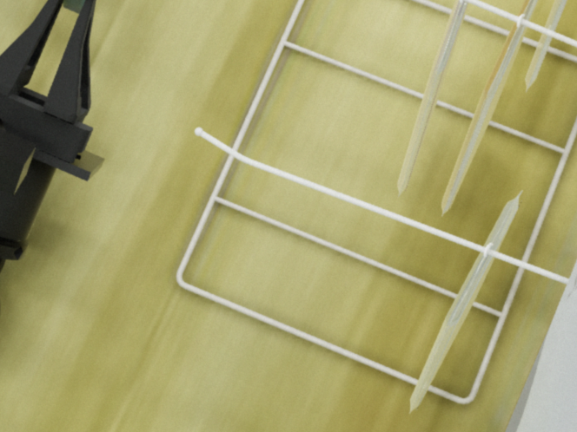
Compared with the orange ruler set packet at [470, 148], is the spot at [318, 31] closer to the camera? Return a boolean.
Answer: false
Compute the depth of the translucent ruler set packet at [551, 22] in camera coordinates. Use m. Reply in plain English.
Answer: About 1.22 m from the camera.
What's the camera depth reading for the spot at [398, 267] (m)? Reply in plain English.
Answer: It's roughly 1.34 m from the lens.
Is the spot at [318, 341] less than 2.2 m from the camera? Return a boolean.
Answer: true
Give me the depth of the spot at [219, 174]. Use m. Reply in plain English.
Answer: That's 1.35 m.
Where along the depth axis is the spot at [366, 310], counting from the camera (m)? Reply in plain English.
Answer: That's 1.33 m.
what is distance between the translucent ruler set packet at [551, 22] and the orange ruler set packet at [470, 148]
Use m. Reply in plain English.
Answer: Roughly 0.11 m.
What is the depth value of the spot at [155, 295] (m)? Reply in plain English.
Answer: 1.32 m or so.
